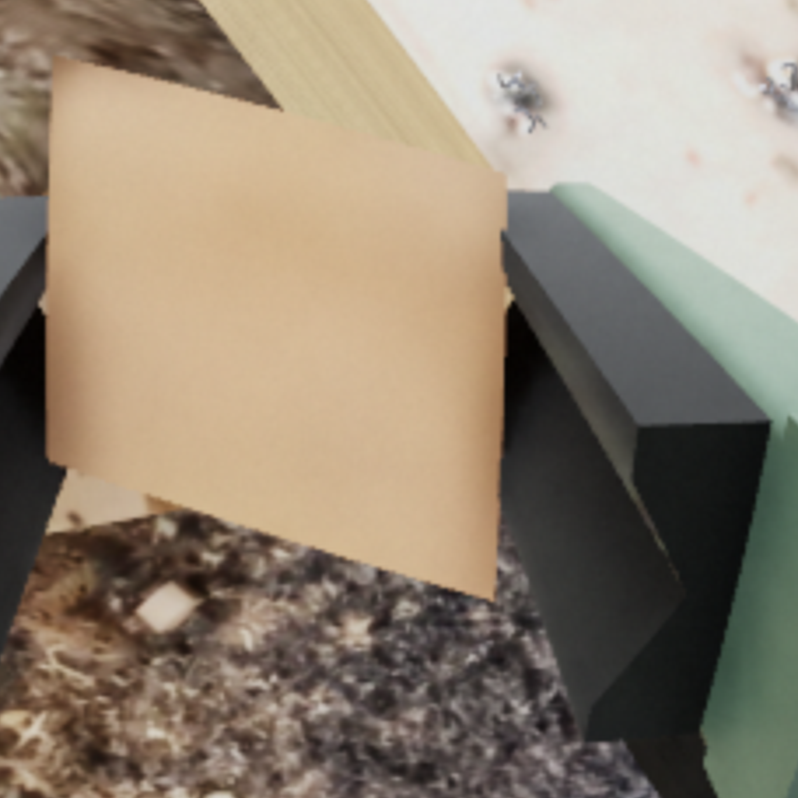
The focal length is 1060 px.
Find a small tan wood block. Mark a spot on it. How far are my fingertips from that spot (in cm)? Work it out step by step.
Where the fingertips would meet: pixel (275, 298), depth ≈ 10.0 cm
Small tan wood block: pixel (327, 379), depth ≈ 8.5 cm
Forward = object depth - fingertip depth = 8.5 - 10.0 = -1.5 cm
Right of the fingertips ≈ 0.4 cm
Down from the fingertips ≈ 0.7 cm
Straight-line distance = √(forward² + right² + down²) = √((-1.5)² + 0.4² + 0.7²) = 1.7 cm
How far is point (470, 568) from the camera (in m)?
0.086
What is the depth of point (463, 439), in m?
0.085
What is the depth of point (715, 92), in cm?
14.6
